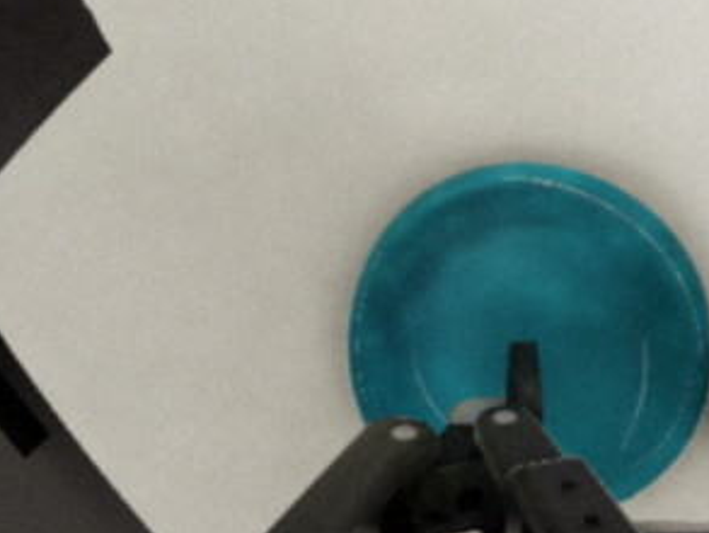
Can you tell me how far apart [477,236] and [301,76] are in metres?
0.061

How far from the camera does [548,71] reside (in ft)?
0.510

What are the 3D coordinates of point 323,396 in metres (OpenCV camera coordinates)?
(-0.010, 0.038, 0.199)

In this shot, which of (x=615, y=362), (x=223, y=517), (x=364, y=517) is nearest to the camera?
(x=364, y=517)

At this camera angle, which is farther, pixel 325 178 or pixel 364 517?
pixel 325 178

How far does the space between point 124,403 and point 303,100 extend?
0.119m

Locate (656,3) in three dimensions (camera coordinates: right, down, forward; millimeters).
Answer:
(68, -64, 143)

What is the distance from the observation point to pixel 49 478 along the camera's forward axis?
137.7cm

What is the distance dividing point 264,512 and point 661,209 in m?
0.158

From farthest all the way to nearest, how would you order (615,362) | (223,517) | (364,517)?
(223,517) → (615,362) → (364,517)

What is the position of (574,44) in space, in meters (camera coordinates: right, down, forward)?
(0.050, -0.054, 0.152)

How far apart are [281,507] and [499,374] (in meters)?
0.090

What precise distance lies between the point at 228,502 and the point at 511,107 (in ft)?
0.515

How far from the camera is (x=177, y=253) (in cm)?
19.9

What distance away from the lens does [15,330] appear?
0.748 ft

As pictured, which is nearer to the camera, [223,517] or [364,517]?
[364,517]

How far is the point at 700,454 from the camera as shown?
0.171 meters

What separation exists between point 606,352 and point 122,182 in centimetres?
14.6

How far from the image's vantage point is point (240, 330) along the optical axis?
0.657ft

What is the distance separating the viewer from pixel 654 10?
14.4 cm

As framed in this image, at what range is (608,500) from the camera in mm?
86

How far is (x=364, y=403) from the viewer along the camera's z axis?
7.11 inches
